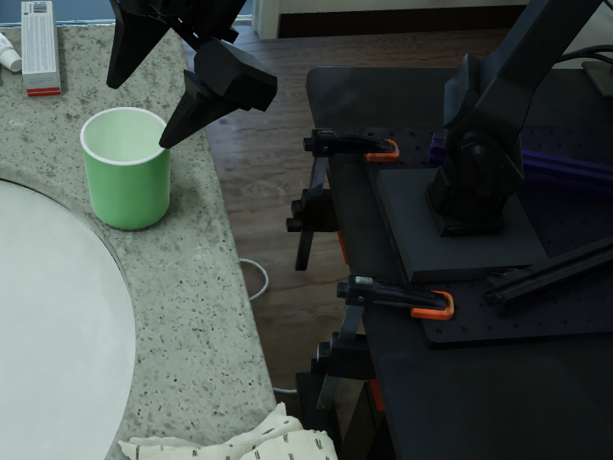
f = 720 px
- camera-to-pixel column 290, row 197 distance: 194.3 cm
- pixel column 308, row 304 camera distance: 170.3 cm
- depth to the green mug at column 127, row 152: 67.6 cm
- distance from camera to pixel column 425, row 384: 63.8 cm
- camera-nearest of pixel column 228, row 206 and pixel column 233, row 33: pixel column 233, row 33
